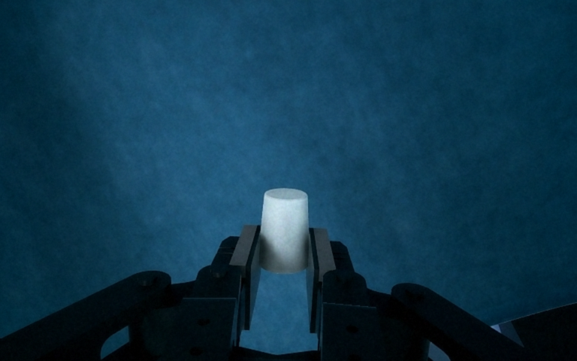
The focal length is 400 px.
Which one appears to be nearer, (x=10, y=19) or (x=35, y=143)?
(x=10, y=19)

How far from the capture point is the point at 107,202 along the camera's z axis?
0.28 m

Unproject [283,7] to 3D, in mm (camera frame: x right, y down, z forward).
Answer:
(-3, -94, 219)

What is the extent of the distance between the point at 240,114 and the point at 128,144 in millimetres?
79

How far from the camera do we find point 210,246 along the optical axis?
10.83 inches

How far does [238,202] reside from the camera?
261 millimetres

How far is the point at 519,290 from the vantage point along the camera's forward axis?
9.67 inches

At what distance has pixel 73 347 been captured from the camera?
84 mm

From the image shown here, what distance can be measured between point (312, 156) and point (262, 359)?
170 mm

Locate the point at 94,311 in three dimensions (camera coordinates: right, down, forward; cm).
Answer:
(-4.5, 3.0, 9.3)

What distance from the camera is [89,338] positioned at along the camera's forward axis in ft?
0.28

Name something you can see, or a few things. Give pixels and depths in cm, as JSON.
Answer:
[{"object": "white stopper", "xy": [279, 223], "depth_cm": 14.0}]

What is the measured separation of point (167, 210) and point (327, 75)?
0.14 metres

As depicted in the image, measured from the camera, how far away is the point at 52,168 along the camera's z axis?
27.8cm

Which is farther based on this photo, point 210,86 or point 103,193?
point 103,193

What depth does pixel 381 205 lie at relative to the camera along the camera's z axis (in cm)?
24.4

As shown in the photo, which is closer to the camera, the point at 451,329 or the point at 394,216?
the point at 451,329

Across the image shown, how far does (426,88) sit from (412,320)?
0.503 ft
